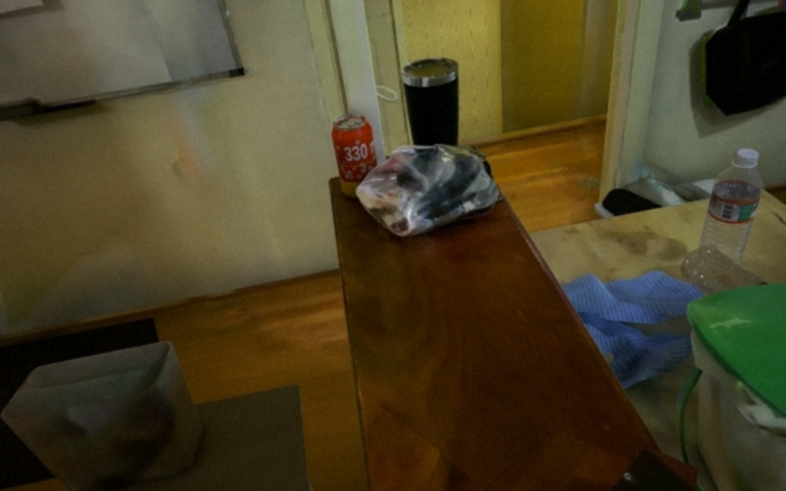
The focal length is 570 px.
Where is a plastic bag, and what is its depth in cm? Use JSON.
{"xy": [417, 185], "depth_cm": 80.3}
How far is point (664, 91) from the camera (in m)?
2.218
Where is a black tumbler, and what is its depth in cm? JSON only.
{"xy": [428, 94], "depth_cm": 87.0}
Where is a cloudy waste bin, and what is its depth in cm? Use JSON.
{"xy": [145, 392], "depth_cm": 109.4}
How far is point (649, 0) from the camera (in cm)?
198.6
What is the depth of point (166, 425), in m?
1.150
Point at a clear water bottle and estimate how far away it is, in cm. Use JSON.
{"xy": [726, 234], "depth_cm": 86.3}
